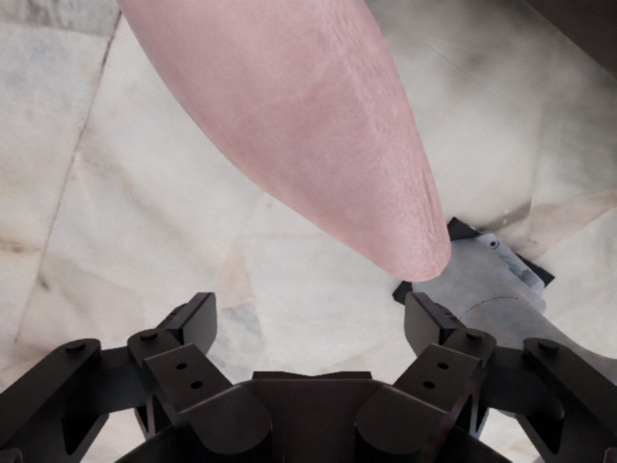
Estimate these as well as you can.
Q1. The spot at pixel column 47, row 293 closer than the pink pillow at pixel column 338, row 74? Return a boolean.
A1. false

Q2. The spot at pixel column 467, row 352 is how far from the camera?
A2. about 9.0 centimetres

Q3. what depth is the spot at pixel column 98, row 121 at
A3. about 46.5 centimetres

